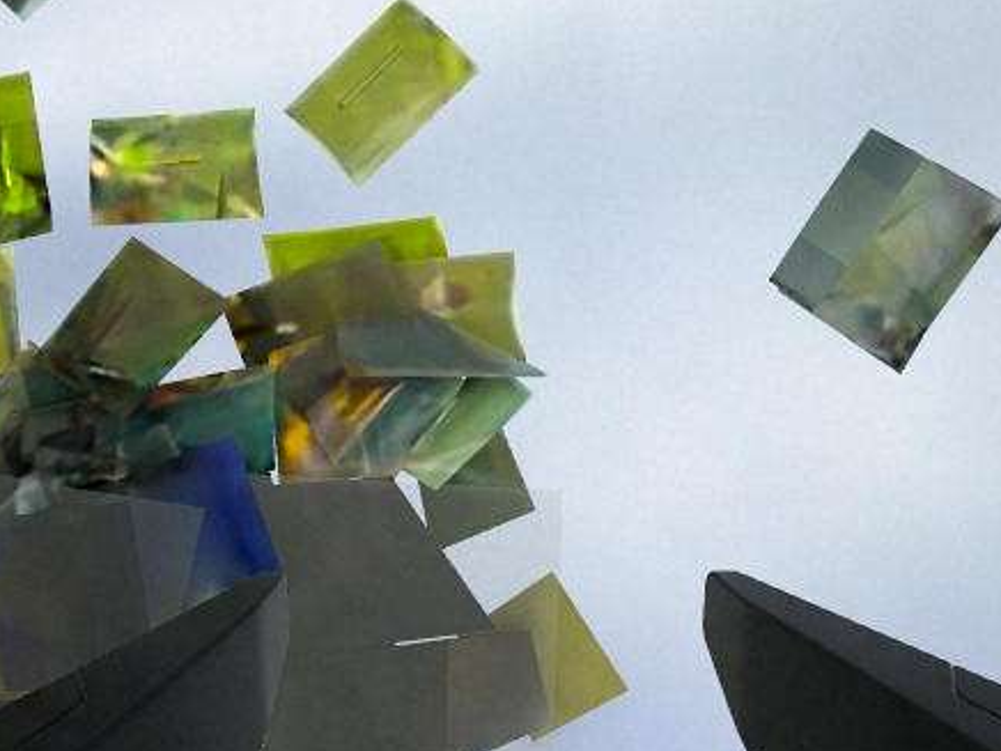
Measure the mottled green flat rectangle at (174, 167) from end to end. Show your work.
Physical size ≈ 4.3 cm
Endpoints: (89, 173), (256, 162)
Apparent size = √((256 − 89)² + (173 − 162)²) = 167 px
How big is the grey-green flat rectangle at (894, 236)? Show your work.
Physical size ≈ 4.5 cm
Endpoints: (833, 328), (943, 166)
Apparent size = √((943 − 833)² + (328 − 166)²) = 196 px
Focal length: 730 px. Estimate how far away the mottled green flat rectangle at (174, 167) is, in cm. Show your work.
Depth = focal length × physical size ÷ apparent size = 730 × 4.3 ÷ 167 = 18.8 cm
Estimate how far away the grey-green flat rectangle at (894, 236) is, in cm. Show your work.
Depth = focal length × physical size ÷ apparent size = 730 × 4.5 ÷ 196 = 16.8 cm
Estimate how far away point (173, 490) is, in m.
0.16
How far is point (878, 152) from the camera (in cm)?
17.0
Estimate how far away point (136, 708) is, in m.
0.06
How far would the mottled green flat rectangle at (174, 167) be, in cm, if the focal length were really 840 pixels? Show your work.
Depth = focal length × physical size ÷ apparent size = 840 × 4.3 ÷ 167 = 21.6 cm
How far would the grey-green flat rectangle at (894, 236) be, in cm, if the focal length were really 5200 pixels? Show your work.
Depth = focal length × physical size ÷ apparent size = 5200 × 4.5 ÷ 196 = 119.4 cm
